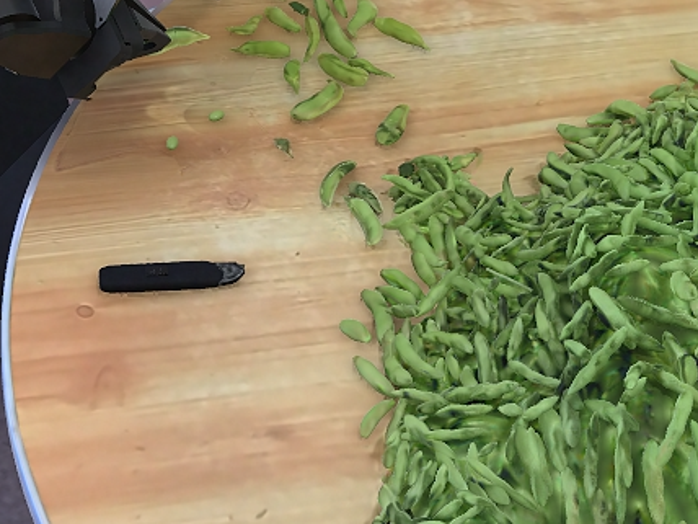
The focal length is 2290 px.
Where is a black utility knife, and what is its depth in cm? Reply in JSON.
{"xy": [154, 279], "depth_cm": 170.9}
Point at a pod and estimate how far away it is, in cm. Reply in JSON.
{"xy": [385, 324], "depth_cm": 169.8}
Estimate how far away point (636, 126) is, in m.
1.888
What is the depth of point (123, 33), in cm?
170.8
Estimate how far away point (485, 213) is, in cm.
177.3
